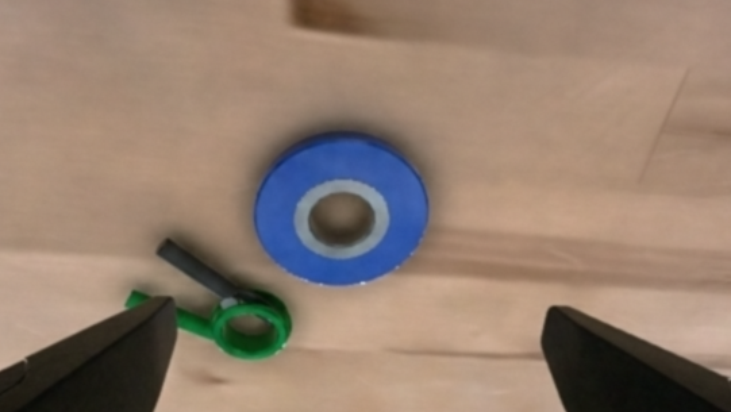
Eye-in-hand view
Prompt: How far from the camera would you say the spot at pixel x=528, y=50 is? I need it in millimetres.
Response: That's 161 millimetres.

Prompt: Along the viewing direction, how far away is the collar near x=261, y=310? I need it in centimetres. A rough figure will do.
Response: Estimated at 19 centimetres.

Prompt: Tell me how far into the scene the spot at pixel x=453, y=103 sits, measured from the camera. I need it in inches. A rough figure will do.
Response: Close to 7 inches.

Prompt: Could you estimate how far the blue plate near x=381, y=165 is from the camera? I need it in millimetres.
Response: 167 millimetres, roughly.

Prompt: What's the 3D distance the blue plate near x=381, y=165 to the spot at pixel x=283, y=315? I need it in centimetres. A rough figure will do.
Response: Approximately 8 centimetres.

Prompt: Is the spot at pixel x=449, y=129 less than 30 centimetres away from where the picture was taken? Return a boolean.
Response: true

